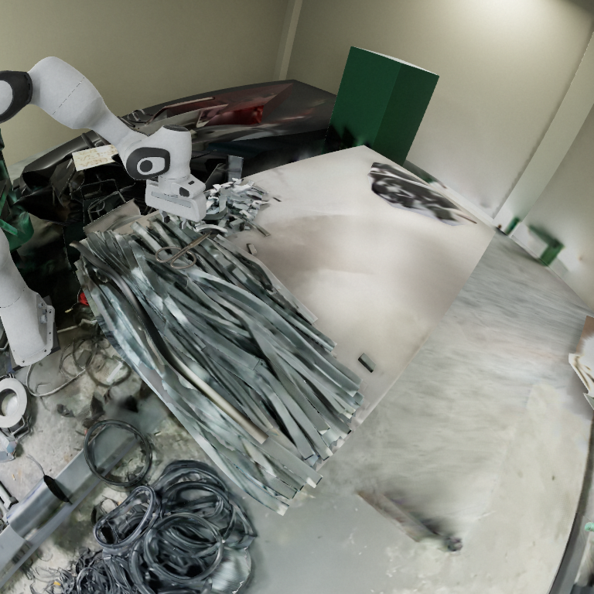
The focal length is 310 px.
Between the spot at (x=340, y=308) and the spot at (x=213, y=315), the nearer to the camera turns out to be the spot at (x=213, y=315).
The estimated distance from the long grey strip at (x=248, y=283) to the dark grey ring at (x=120, y=484) is 1.018 metres.
The dark grey ring at (x=120, y=484) lies at roughly 0.967 metres from the camera.
Of the spot at (x=360, y=189) and the spot at (x=298, y=586), the camera is closer to the spot at (x=298, y=586).
Taking the long grey strip at (x=248, y=283) as the reference, the spot at (x=424, y=548) is farther away by 0.162 metres.
